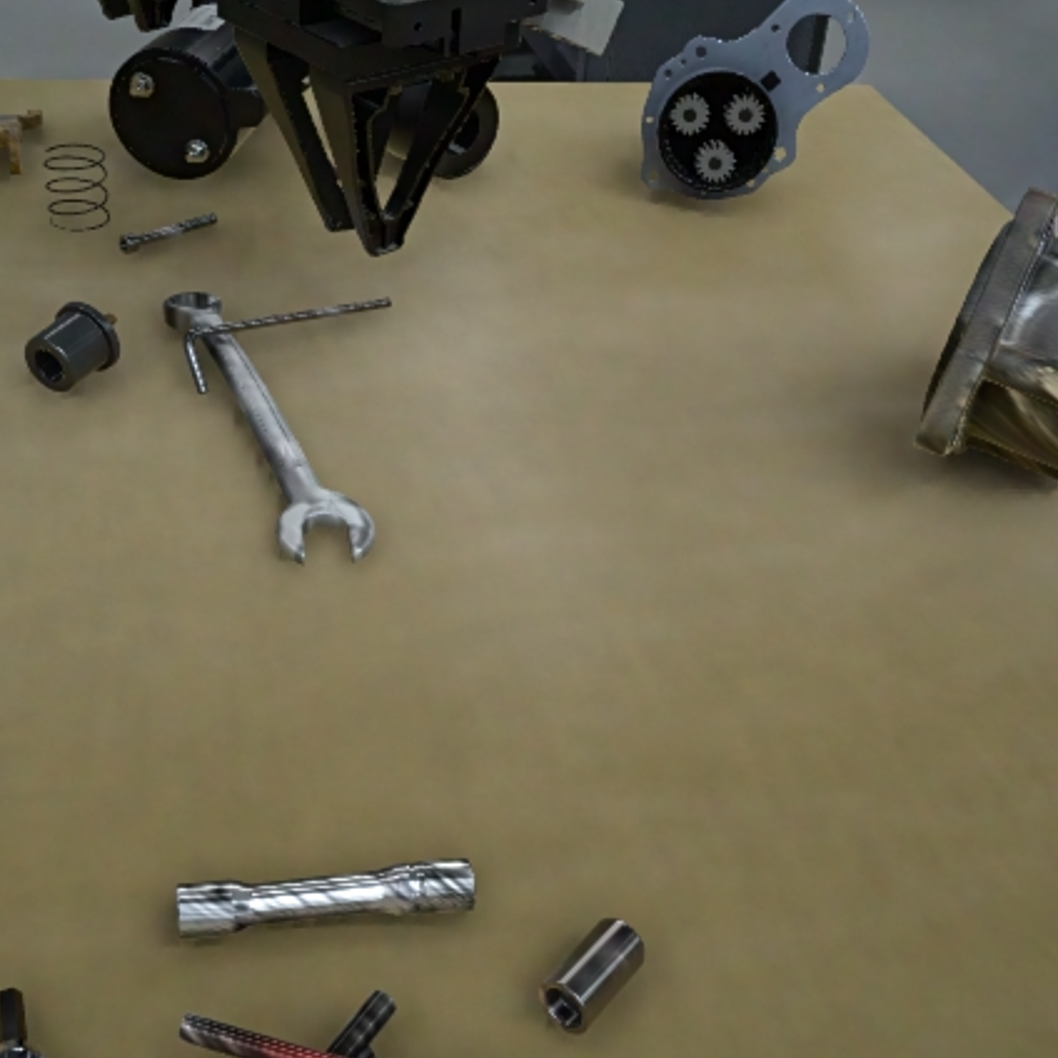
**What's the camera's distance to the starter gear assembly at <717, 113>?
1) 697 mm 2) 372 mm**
1

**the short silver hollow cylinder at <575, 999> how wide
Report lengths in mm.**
13 mm

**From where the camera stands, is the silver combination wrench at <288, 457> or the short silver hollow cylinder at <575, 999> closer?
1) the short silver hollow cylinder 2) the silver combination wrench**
1

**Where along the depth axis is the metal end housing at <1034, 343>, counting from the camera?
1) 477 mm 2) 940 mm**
1

